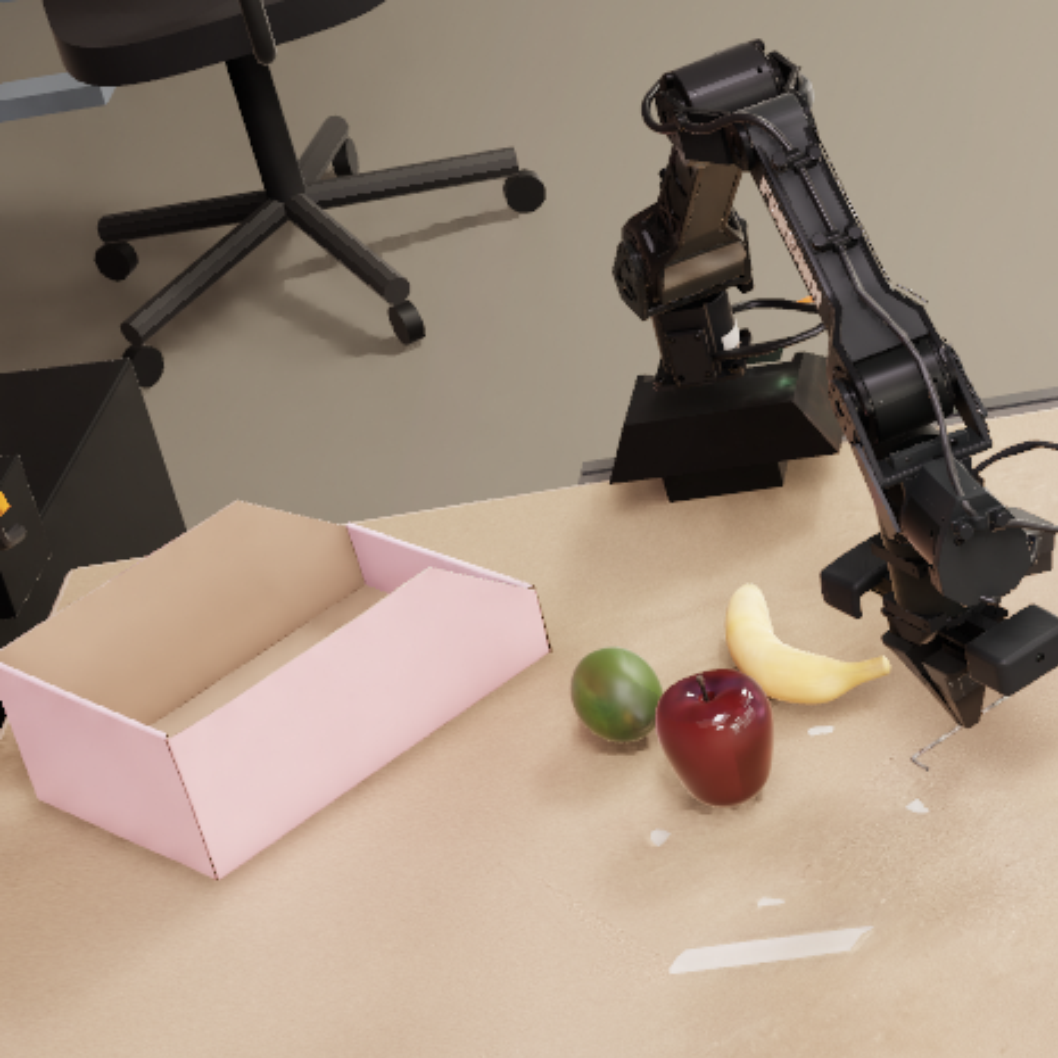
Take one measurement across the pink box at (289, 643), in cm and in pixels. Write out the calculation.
Actual size: about 32.2 cm
Endpoints: (50, 804), (430, 550)
Size in pixels = sqrt((430 - 50)^2 + (804 - 550)^2) = 457 px
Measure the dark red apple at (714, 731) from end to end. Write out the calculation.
Actual size: about 8.8 cm
Endpoints: (714, 668), (714, 807)
Size in pixels = 807 - 668 = 139 px
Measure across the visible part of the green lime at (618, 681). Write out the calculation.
Actual size: about 6.3 cm
Endpoints: (603, 739), (627, 648)
Size in pixels = sqrt((627 - 603)^2 + (739 - 648)^2) = 94 px
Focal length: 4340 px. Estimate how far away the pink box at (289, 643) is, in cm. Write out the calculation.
Depth = focal length * actual size / size in pixels = 4340 * 32.2 / 457 = 305.8 cm
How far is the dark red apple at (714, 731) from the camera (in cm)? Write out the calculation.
Depth = focal length * actual size / size in pixels = 4340 * 8.8 / 139 = 274.8 cm
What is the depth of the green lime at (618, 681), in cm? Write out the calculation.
Depth = focal length * actual size / size in pixels = 4340 * 6.3 / 94 = 290.9 cm
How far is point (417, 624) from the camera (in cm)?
289.5
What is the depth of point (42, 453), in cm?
350.1
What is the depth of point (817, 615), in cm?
296.0
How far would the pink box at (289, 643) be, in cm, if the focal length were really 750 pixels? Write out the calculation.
Depth = focal length * actual size / size in pixels = 750 * 32.2 / 457 = 52.8 cm
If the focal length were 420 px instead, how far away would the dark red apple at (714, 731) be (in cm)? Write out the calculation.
Depth = focal length * actual size / size in pixels = 420 * 8.8 / 139 = 26.6 cm
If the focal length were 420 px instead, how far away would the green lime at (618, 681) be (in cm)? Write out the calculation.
Depth = focal length * actual size / size in pixels = 420 * 6.3 / 94 = 28.1 cm
